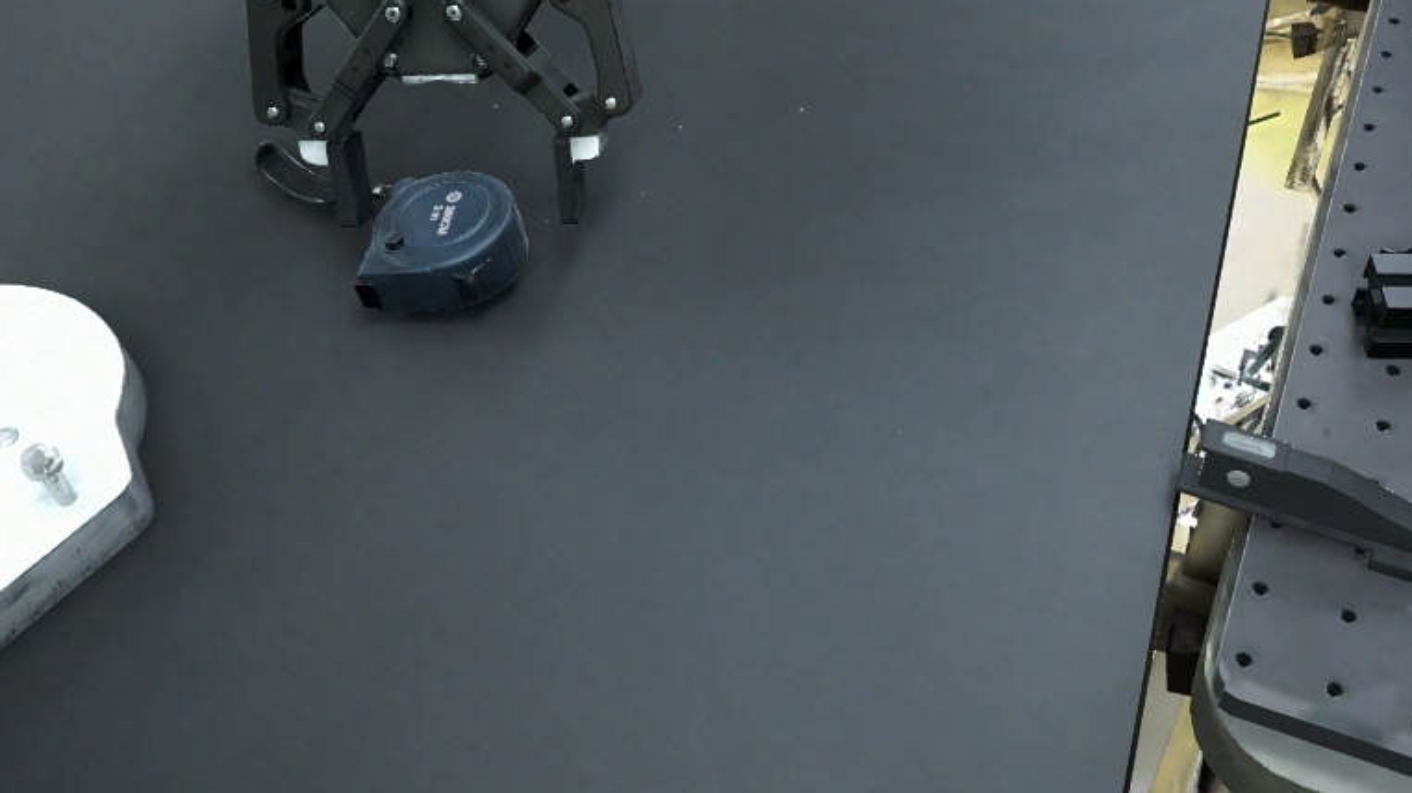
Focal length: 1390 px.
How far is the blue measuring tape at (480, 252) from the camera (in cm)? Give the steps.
Physical span: about 6.3 cm
Edges: (371, 245), (525, 236)
Span in pixels = sqrt((525 - 371)^2 + (245 - 236)^2) = 154 px
Distance = focal length * physical span / span in pixels = 1390 * 6.3 / 154 = 56.9 cm
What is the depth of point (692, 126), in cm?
67.0
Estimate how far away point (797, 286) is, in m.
0.596
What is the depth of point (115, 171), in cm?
65.5
